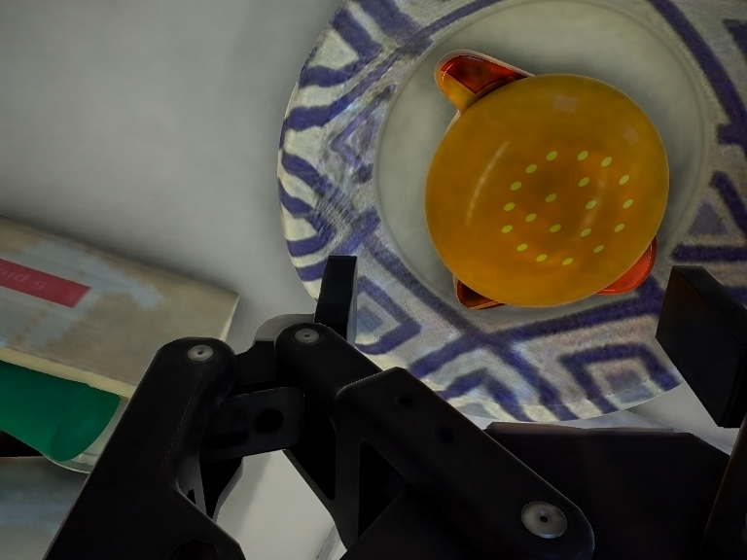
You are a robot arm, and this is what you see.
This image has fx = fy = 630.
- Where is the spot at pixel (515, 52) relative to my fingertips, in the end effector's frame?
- Right: 0.6 centimeters, up: 5.2 centimeters, forward: 4.4 centimeters
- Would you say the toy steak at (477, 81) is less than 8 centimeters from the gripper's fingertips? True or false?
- True
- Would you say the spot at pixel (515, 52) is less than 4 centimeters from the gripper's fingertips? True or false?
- False
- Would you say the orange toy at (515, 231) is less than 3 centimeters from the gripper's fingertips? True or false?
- True
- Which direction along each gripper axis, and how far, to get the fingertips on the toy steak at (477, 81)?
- Left: 0.6 centimeters, up: 4.6 centimeters, forward: 3.0 centimeters
